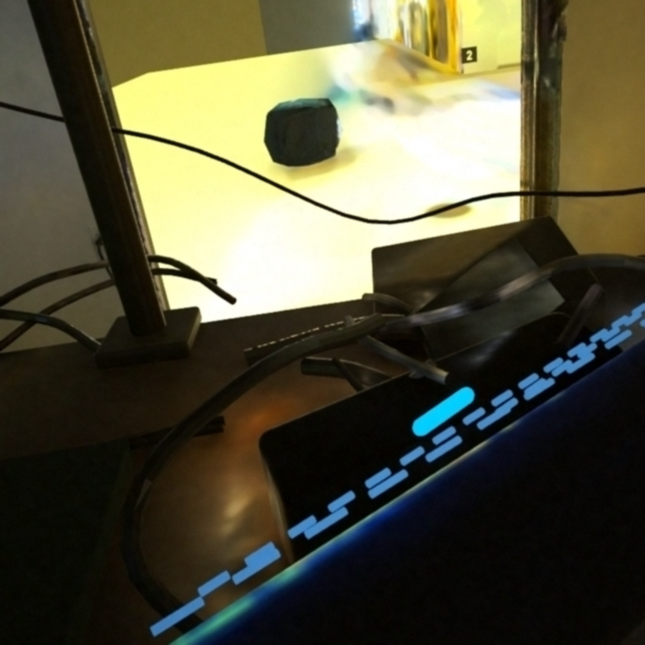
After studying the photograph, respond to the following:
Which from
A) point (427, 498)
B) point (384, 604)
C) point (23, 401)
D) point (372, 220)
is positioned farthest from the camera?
point (372, 220)

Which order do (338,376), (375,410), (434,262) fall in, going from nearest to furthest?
(375,410) → (338,376) → (434,262)

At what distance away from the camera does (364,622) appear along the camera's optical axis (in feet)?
0.476

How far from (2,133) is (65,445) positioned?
5.494 ft

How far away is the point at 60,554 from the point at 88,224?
174.0cm

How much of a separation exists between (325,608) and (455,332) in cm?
21.4

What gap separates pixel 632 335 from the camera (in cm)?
35.2

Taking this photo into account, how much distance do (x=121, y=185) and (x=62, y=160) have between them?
155.8 centimetres

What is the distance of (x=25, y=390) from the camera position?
1.297 feet

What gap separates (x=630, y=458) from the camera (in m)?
0.180

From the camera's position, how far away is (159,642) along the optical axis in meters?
0.221

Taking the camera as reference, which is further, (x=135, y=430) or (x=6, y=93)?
(x=6, y=93)

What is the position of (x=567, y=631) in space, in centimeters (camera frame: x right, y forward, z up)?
(5.2, 13.6, -6.6)

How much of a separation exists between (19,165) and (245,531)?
178.4 centimetres

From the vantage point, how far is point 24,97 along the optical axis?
5.547ft

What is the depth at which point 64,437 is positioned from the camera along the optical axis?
343 mm

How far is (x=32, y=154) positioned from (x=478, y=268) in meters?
1.677

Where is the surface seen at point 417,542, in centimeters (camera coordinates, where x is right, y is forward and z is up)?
(2.4, 16.4, -5.6)

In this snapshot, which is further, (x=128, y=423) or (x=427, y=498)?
(x=128, y=423)

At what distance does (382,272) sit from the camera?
0.427 meters

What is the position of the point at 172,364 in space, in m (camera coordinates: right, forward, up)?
(-0.093, 0.397, -0.026)

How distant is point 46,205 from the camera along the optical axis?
1820mm

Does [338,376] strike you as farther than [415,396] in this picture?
Yes
